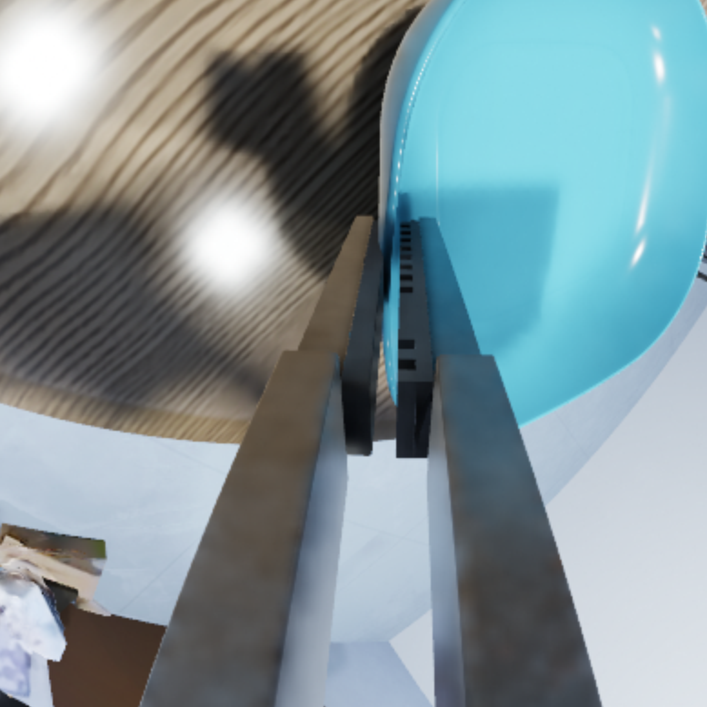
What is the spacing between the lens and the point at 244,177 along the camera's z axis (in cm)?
11.6

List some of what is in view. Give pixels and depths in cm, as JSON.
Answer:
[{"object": "flat carton", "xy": [71, 551], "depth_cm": 102.4}]

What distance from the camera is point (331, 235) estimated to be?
137 millimetres

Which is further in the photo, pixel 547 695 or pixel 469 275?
pixel 469 275

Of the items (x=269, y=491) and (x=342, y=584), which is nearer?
(x=269, y=491)

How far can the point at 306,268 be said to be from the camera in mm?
139

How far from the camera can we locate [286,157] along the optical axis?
0.118 metres

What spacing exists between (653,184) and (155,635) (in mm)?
1883

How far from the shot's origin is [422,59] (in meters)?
0.056

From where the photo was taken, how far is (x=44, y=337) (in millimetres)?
114

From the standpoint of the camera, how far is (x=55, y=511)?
100.5 centimetres

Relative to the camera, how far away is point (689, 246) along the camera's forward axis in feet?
0.426

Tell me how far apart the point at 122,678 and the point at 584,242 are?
170.6 cm

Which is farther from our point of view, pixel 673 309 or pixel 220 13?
pixel 673 309

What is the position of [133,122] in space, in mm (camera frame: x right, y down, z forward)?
(-57, -55, 96)

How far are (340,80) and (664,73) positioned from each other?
0.107 m

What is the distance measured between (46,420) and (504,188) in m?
1.084

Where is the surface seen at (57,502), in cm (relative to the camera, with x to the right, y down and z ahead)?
(-77.5, 41.5, 99.4)
